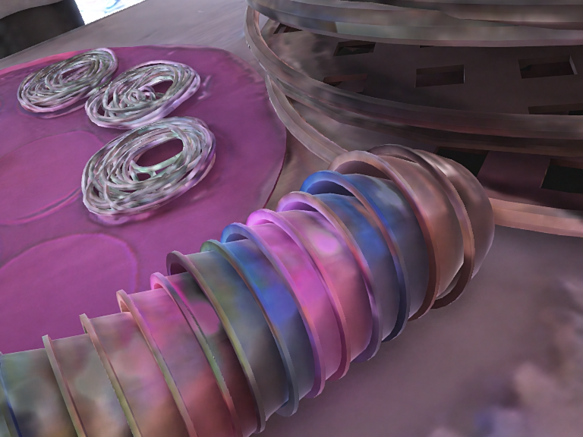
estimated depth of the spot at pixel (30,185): 31.7 cm.
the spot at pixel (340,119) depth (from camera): 24.4 cm.
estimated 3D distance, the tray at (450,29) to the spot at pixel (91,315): 17.5 cm.
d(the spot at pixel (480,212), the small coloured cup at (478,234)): 0.7 cm.
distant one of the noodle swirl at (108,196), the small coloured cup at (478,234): The noodle swirl.
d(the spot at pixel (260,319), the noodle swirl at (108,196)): 15.9 cm.
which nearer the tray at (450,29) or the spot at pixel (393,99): The tray at (450,29).
